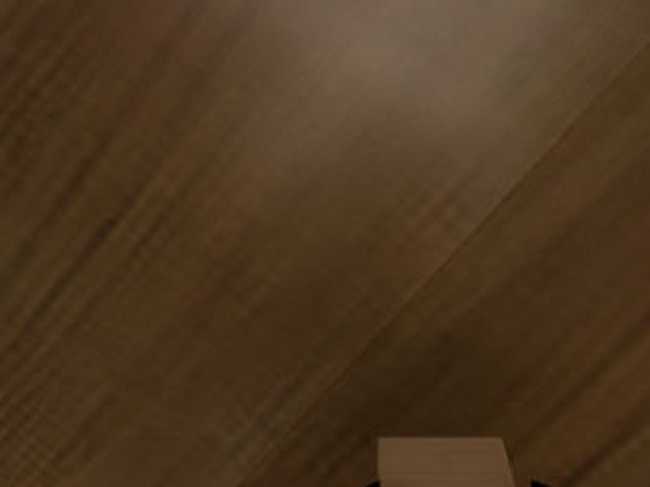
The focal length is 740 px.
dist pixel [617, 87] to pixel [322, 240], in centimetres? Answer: 8.3
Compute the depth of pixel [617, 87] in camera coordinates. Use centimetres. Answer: 17.7
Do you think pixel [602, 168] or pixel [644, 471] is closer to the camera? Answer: pixel [602, 168]
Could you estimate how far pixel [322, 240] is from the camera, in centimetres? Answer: 19.5
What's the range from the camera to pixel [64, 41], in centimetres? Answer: 18.1
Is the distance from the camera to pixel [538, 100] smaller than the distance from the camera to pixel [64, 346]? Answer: Yes.
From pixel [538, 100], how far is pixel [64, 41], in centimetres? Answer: 11.6
